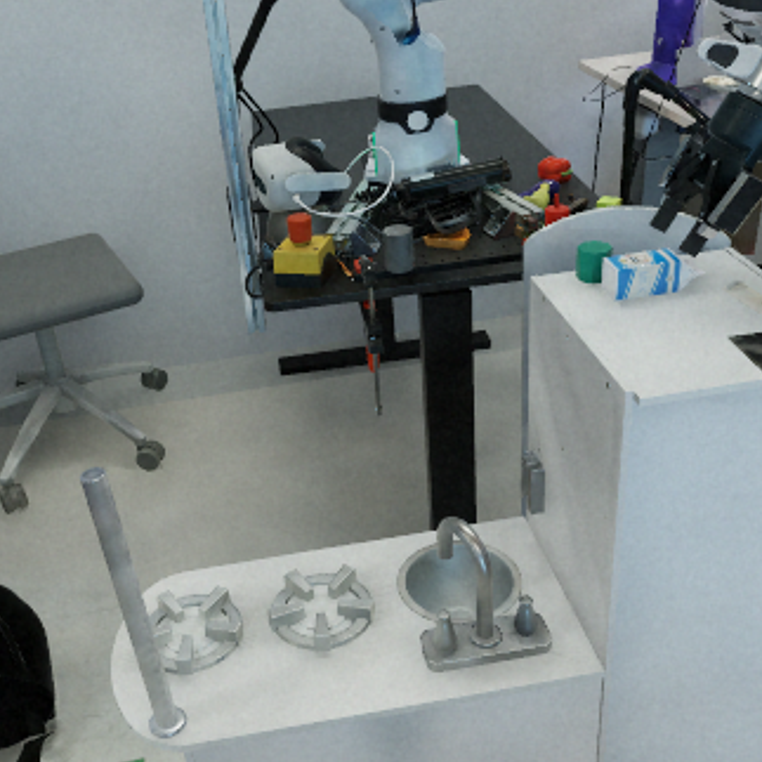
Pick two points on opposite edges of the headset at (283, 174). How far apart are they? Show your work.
True span ≈ 13.3 cm
Edges: (255, 179), (333, 167)
Apparent span = √((333 − 255)² + (179 − 167)²) = 79 px
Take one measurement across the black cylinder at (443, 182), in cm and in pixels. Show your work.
True span ≈ 25.2 cm
Edges: (361, 200), (509, 168)
Apparent span = √((509 − 361)² + (200 − 168)²) = 151 px
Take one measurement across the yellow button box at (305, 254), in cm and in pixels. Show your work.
True span ≈ 11.2 cm
Edges: (305, 212), (305, 287)
Apparent span = 287 − 212 = 75 px
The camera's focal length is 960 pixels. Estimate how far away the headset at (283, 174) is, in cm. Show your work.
Depth = focal length × true span ÷ apparent span = 960 × 13.3 ÷ 79 = 161.6 cm
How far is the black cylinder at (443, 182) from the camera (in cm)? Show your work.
Depth = focal length × true span ÷ apparent span = 960 × 25.2 ÷ 151 = 160.2 cm
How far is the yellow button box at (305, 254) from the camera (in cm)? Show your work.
Depth = focal length × true span ÷ apparent span = 960 × 11.2 ÷ 75 = 143.4 cm
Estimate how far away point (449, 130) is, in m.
1.65
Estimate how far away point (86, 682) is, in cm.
178.1
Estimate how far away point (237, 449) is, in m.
2.41
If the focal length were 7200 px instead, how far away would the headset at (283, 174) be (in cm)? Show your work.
Depth = focal length × true span ÷ apparent span = 7200 × 13.3 ÷ 79 = 1212.2 cm
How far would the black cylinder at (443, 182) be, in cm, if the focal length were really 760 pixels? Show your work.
Depth = focal length × true span ÷ apparent span = 760 × 25.2 ÷ 151 = 126.8 cm
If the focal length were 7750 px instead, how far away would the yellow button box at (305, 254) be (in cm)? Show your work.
Depth = focal length × true span ÷ apparent span = 7750 × 11.2 ÷ 75 = 1157.3 cm
